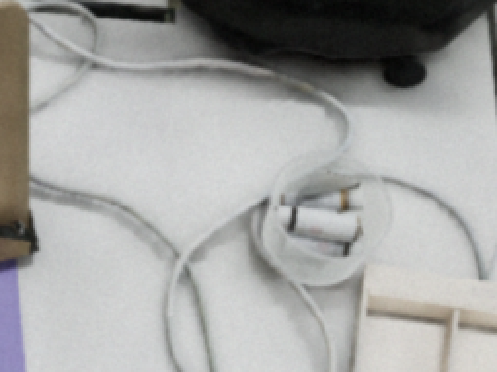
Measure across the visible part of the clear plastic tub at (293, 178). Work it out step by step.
True span ~ 12.4 cm
Edge pixels: (277, 262), (368, 165)
Apparent span = sqrt((368 - 277)**2 + (262 - 165)**2) = 133 px
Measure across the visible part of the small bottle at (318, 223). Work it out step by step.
True span ~ 6.4 cm
Edge pixels: (290, 219), (358, 229)
Apparent span = sqrt((358 - 290)**2 + (229 - 219)**2) = 69 px
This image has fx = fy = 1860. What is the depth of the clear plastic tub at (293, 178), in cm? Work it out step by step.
Distance from the camera = focal length * true span / apparent span = 1860 * 12.4 / 133 = 173.4 cm
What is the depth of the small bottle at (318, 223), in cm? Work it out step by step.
Distance from the camera = focal length * true span / apparent span = 1860 * 6.4 / 69 = 172.5 cm
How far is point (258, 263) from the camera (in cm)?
176.7
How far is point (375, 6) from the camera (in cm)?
179.5
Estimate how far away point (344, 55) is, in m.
1.84
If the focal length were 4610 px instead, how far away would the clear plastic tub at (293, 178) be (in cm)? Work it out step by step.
Distance from the camera = focal length * true span / apparent span = 4610 * 12.4 / 133 = 429.8 cm
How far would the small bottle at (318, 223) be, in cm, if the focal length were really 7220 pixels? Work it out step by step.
Distance from the camera = focal length * true span / apparent span = 7220 * 6.4 / 69 = 669.7 cm
